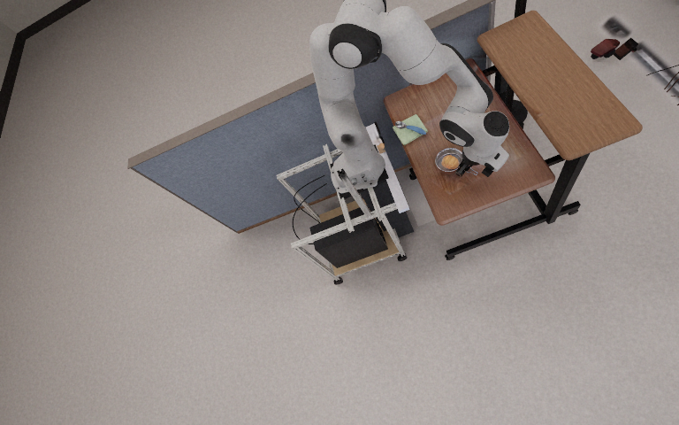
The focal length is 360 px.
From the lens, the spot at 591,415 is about 4.6ft away.
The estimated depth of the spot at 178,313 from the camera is 7.3ft.
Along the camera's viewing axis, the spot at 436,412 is 5.2ft out.
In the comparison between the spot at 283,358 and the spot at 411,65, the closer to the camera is the spot at 411,65.
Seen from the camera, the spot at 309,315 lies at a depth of 6.4ft.
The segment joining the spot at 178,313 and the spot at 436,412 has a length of 5.2ft.
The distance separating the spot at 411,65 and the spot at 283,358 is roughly 5.2ft.
